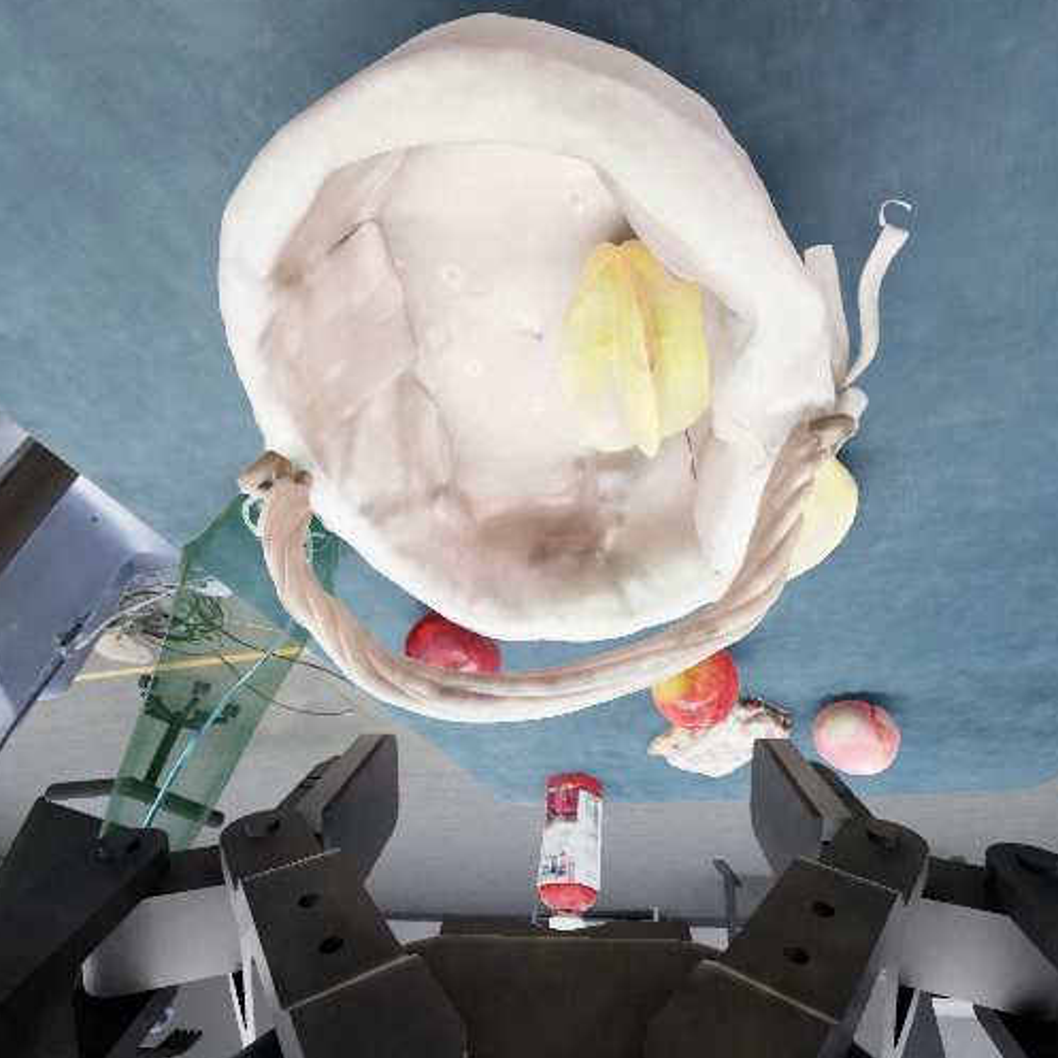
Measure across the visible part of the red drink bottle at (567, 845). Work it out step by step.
Actual size ≈ 7.2 cm
Edges: (542, 845), (599, 846)
Size in the image = √((599 - 542)² + (846 - 845)²) = 57 px
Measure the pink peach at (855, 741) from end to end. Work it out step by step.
Actual size ≈ 6.7 cm
Edges: (855, 700), (855, 774)
Size in the image = 774 - 700 = 74 px
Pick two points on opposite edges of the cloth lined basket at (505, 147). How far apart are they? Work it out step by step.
Actual size ≈ 17.5 cm
Edges: (368, 692), (655, 68)
Size in the image = √((655 - 368)² + (692 - 68)²) = 687 px
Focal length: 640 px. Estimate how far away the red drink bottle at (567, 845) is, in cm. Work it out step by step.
Distance from the camera = focal length × actual size / size in the image = 640 × 7.2 / 57 = 80.8 cm
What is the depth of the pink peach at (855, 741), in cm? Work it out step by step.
Distance from the camera = focal length × actual size / size in the image = 640 × 6.7 / 74 = 57.9 cm
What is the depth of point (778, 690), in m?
0.62
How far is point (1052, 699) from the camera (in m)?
0.59
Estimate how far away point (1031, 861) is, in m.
0.09
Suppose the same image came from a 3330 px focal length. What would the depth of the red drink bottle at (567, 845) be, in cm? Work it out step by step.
Distance from the camera = focal length × actual size / size in the image = 3330 × 7.2 / 57 = 420.6 cm
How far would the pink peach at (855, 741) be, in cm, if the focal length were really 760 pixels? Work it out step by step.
Distance from the camera = focal length × actual size / size in the image = 760 × 6.7 / 74 = 68.8 cm
